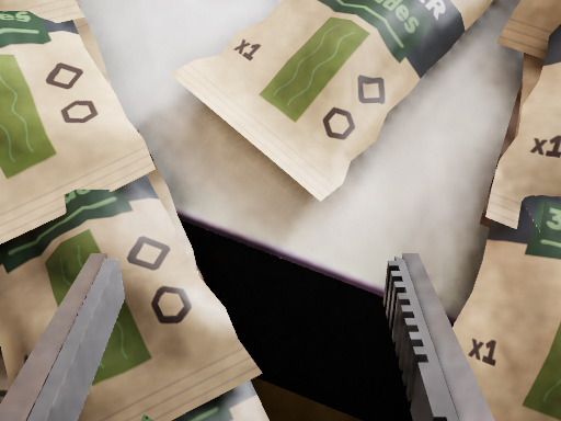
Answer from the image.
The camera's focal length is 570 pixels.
Tell me the distance from the viewpoint to the loose brown pouch located at (316, 107). (Unit: centimetres) Use a full sentence.

The loose brown pouch located at (316, 107) sits 18.7 centimeters from the camera.

Tell me the distance from the viewpoint to pixel (306, 157). (Unit: centimetres) Use a full sentence.

Pixel (306, 157) sits 18.5 centimeters from the camera.

Tell me the distance from the viewpoint to pixel (350, 67). (Unit: centimetres) Use a full sentence.

Pixel (350, 67) sits 18.8 centimeters from the camera.

Tell me the distance from the viewpoint to pixel (255, 272). (Unit: centimetres) Use a full sentence.

Pixel (255, 272) sits 18.6 centimeters from the camera.

Tell me the distance from the viewpoint to pixel (431, 40). (Unit: centimetres) Use a full sentence.

Pixel (431, 40) sits 19.7 centimeters from the camera.

Tell me the distance from the viewpoint to pixel (413, 407). (Unit: centimetres) Use a full sentence.

Pixel (413, 407) sits 10.4 centimeters from the camera.

